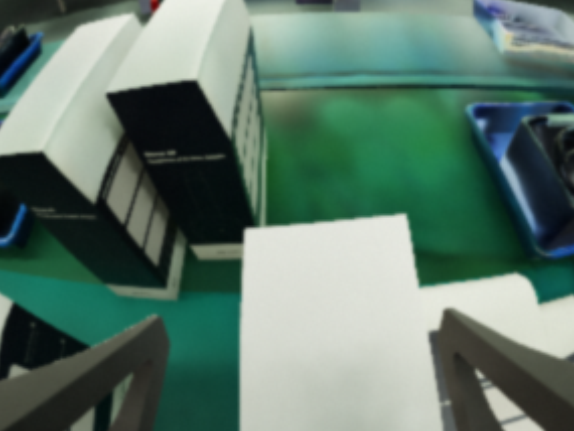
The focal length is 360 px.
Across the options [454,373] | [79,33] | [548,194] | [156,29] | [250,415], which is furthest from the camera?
[548,194]

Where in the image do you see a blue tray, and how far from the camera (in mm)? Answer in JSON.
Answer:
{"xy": [488, 117], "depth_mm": 589}

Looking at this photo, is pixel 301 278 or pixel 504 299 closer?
pixel 301 278

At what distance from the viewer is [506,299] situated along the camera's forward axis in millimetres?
403

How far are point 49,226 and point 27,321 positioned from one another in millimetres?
116

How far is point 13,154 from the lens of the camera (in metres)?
0.236

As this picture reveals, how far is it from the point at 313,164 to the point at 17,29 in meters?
1.007

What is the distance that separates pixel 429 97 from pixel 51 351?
0.756m

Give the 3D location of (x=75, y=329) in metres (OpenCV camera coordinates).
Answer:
(-0.311, 0.177, 0.460)

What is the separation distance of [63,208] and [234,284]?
0.257 meters

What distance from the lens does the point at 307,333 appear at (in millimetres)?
154

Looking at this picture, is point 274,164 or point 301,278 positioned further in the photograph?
point 274,164

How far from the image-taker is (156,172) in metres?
0.352

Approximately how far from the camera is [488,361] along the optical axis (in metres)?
0.073

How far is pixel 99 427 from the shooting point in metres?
0.327

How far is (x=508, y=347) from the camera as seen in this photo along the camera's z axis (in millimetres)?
70

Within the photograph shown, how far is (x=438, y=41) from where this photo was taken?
79.4cm

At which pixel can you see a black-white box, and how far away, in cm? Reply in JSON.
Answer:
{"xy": [188, 49], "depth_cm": 28.7}

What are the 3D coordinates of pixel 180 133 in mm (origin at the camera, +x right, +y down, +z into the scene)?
(-96, -70, 309)
